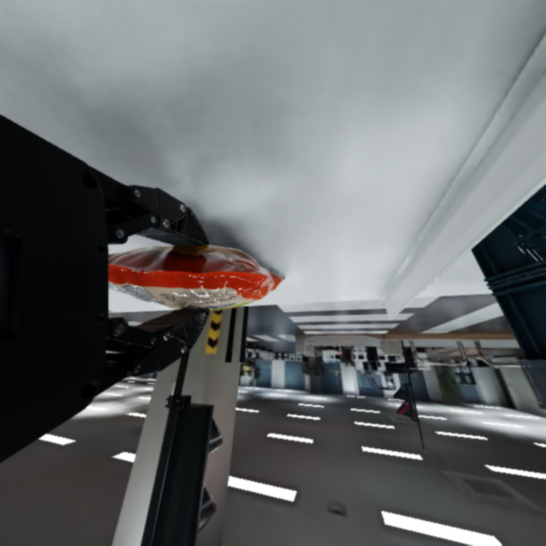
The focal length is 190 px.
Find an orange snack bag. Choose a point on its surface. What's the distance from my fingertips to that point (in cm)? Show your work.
Where the fingertips would meet: pixel (198, 277), depth ≈ 19.1 cm
Orange snack bag: pixel (152, 281), depth ≈ 13.7 cm
Ahead = object depth − fingertip depth = 13.7 − 19.1 = -5.4 cm
Right of the fingertips ≈ -1.4 cm
Down from the fingertips ≈ 0.2 cm
Distance = √(ahead² + right² + down²) = √((-5.4)² + (-1.4)² + 0.2²) = 5.6 cm
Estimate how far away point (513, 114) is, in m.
0.11
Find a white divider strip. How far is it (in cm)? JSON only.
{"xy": [522, 144], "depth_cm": 10.4}
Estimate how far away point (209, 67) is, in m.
0.10
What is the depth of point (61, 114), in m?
0.12
